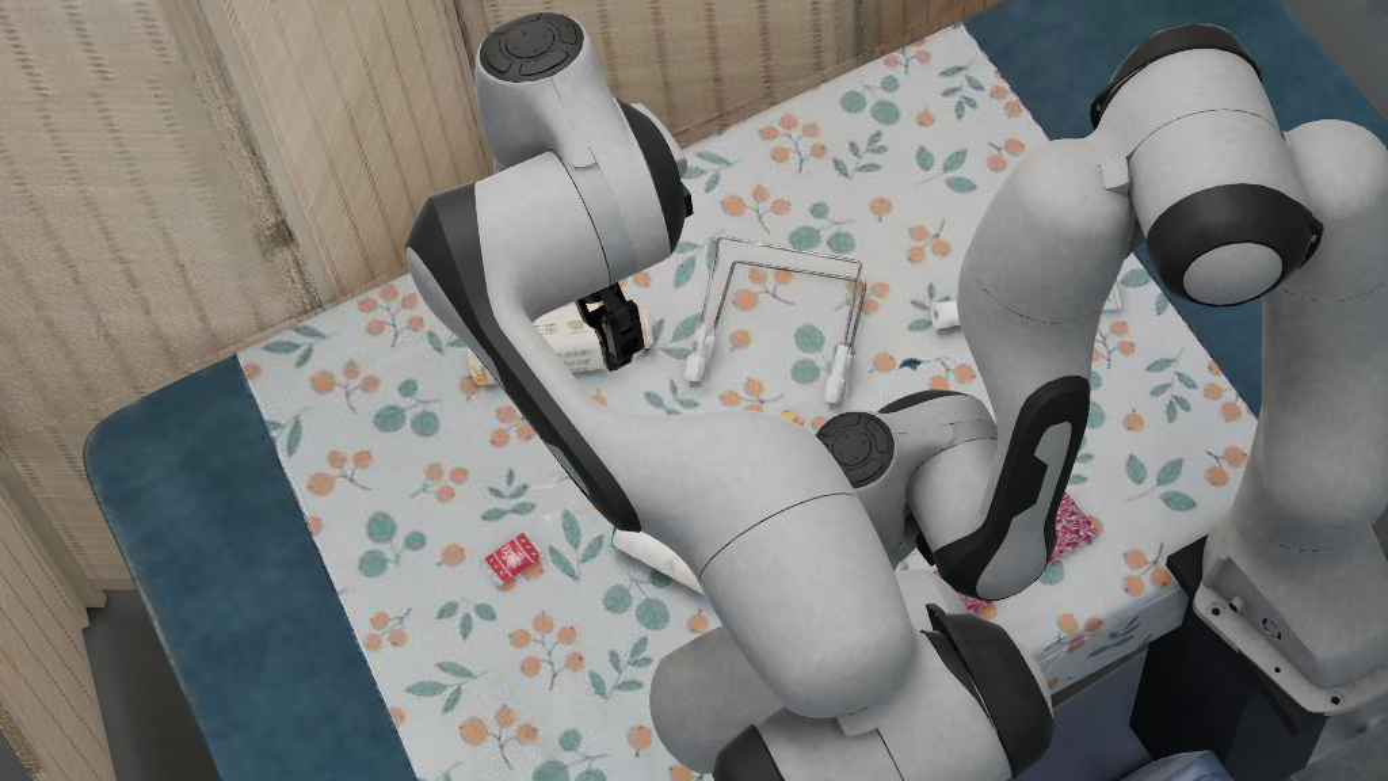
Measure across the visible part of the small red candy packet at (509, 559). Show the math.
Actual size: about 5.5 cm
Opposite edges: (489, 573), (535, 542)
Apparent size = sqrt((535 - 489)^2 + (573 - 542)^2) = 55 px
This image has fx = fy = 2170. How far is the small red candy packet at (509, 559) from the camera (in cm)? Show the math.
Depth = focal length * actual size / apparent size = 2170 * 5.5 / 55 = 217.0 cm
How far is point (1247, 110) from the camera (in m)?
1.495
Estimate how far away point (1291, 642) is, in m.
1.963
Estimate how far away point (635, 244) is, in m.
1.383
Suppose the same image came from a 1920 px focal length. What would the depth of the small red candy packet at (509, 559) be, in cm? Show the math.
Depth = focal length * actual size / apparent size = 1920 * 5.5 / 55 = 192.0 cm
